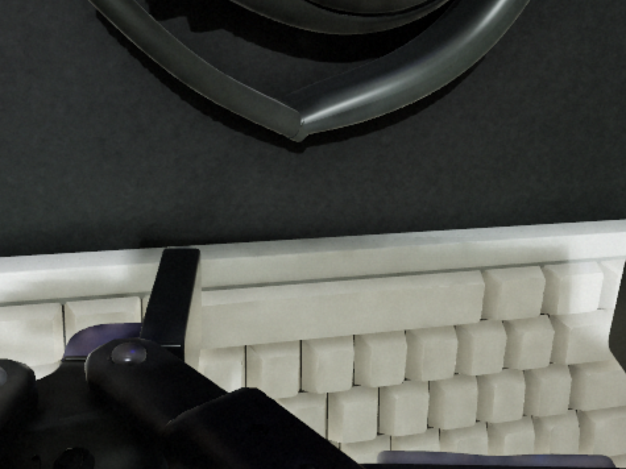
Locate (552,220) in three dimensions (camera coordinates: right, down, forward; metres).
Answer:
(0.091, -0.005, 0.318)

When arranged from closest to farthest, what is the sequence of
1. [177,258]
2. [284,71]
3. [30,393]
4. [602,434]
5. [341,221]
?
[30,393]
[177,258]
[284,71]
[341,221]
[602,434]

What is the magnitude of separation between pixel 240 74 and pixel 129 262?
0.227ft

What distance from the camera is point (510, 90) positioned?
11.57 inches

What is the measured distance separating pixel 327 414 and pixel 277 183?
0.081 meters

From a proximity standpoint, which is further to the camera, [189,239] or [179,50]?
[189,239]

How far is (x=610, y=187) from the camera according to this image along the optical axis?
1.055 ft

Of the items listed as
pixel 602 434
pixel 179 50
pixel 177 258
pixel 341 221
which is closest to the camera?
pixel 177 258

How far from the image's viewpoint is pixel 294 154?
0.900ft

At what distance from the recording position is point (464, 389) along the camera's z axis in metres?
0.289

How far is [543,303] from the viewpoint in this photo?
0.983ft

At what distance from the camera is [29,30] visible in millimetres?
235

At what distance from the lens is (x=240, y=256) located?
25.9 cm

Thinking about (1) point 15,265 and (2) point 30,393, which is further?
(1) point 15,265

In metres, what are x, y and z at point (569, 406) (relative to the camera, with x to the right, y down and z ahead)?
(0.096, 0.064, 0.312)

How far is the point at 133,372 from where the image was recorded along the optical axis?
4.38 inches

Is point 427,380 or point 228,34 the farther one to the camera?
point 427,380

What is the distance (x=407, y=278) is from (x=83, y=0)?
5.36 inches

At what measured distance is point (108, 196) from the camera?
25.8cm

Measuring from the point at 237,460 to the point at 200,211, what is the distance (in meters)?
0.186

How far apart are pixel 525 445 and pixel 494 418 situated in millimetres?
17

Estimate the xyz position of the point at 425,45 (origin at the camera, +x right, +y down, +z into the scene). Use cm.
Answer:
(3.4, -5.8, 25.4)
